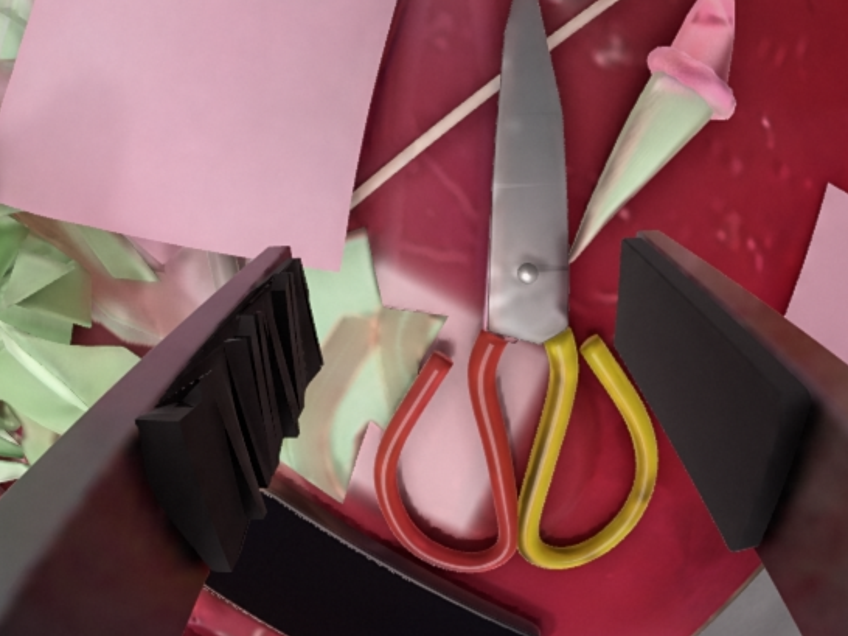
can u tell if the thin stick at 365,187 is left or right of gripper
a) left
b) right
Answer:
a) left
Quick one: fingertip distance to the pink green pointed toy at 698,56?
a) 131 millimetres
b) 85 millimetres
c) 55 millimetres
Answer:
a) 131 millimetres
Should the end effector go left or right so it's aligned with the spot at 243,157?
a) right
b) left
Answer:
b) left
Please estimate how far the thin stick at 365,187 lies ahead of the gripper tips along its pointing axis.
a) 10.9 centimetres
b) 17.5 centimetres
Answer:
a) 10.9 centimetres
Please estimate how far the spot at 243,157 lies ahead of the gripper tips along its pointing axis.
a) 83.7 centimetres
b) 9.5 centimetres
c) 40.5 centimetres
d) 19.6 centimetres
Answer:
b) 9.5 centimetres
